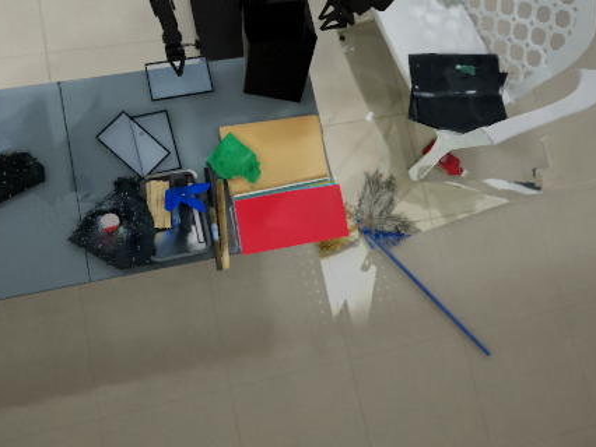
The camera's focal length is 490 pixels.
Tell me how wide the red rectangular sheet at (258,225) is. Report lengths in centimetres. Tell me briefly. Somewhere near 23 cm.
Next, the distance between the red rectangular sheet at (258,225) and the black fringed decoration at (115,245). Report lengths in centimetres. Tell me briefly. 50 cm
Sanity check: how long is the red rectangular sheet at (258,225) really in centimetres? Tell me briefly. close to 41 cm
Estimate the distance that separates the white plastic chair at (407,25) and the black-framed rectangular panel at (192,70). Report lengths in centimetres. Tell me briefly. About 115 cm apart.
